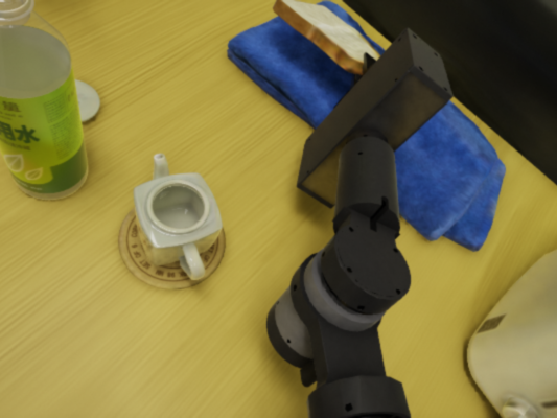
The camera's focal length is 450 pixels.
When the water bottle @ (30, 86) and the bread slice @ (340, 39) are compared by distance to the camera, the closer is the water bottle.
When the surface at (487, 391) and the surface at (13, 102) are compared by distance to the camera, the closer is the surface at (13, 102).
When the surface at (497, 232) and the surface at (95, 139) are compared by distance to the camera, the closer is the surface at (95, 139).
When the surface at (53, 392) and the surface at (481, 379) are compared by distance to the camera, the closer is the surface at (53, 392).
